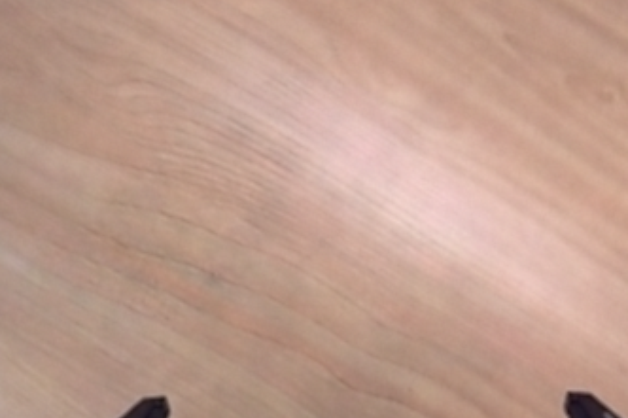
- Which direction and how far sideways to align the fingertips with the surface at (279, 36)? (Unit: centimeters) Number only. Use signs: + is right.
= -4.3
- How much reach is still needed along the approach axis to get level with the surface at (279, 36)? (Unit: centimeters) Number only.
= 18.7
